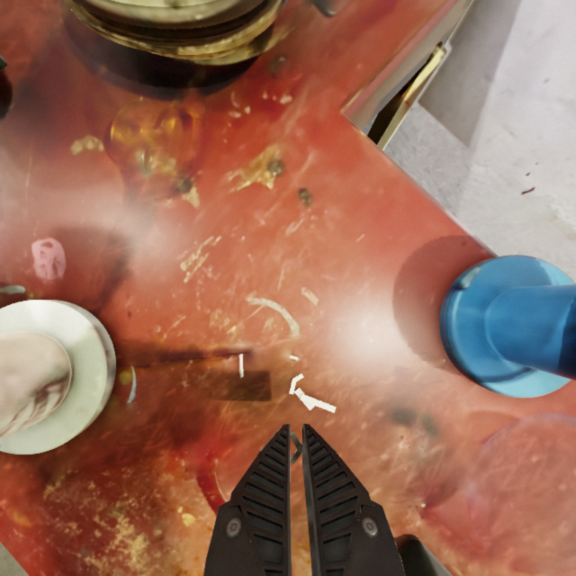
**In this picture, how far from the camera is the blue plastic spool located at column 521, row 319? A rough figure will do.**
14 centimeters

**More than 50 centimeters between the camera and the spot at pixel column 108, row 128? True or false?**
False

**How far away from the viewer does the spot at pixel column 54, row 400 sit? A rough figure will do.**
15 centimeters

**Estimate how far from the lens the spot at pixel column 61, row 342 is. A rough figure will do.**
17 centimeters

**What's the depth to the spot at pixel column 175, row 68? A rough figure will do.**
20 centimeters

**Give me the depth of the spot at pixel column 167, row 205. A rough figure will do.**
19 centimeters

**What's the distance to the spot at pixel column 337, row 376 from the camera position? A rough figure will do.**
18 centimeters

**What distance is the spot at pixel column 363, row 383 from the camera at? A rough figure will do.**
18 centimeters

